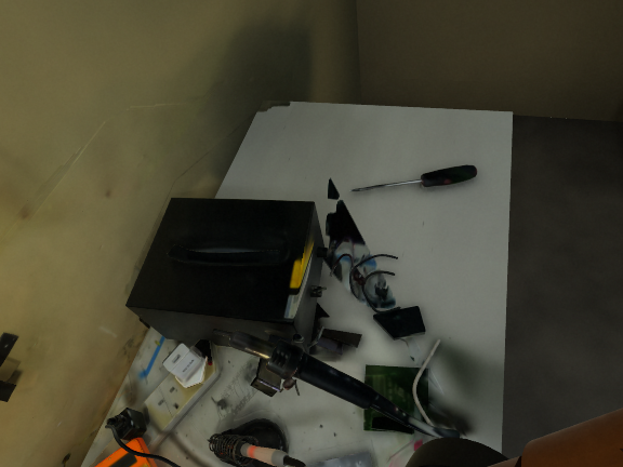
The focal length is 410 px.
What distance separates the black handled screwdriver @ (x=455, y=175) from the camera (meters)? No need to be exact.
About 0.76m

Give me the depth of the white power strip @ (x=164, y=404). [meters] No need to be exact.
About 0.59m

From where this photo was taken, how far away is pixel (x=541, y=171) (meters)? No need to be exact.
About 1.70m

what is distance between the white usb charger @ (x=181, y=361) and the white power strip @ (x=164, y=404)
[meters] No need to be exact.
About 0.08m

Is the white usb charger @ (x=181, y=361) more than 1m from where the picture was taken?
Nope

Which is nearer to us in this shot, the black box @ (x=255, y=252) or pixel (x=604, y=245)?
The black box @ (x=255, y=252)

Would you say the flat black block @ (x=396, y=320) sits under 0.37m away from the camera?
Nope

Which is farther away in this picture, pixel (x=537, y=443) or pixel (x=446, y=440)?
Pixel (x=446, y=440)

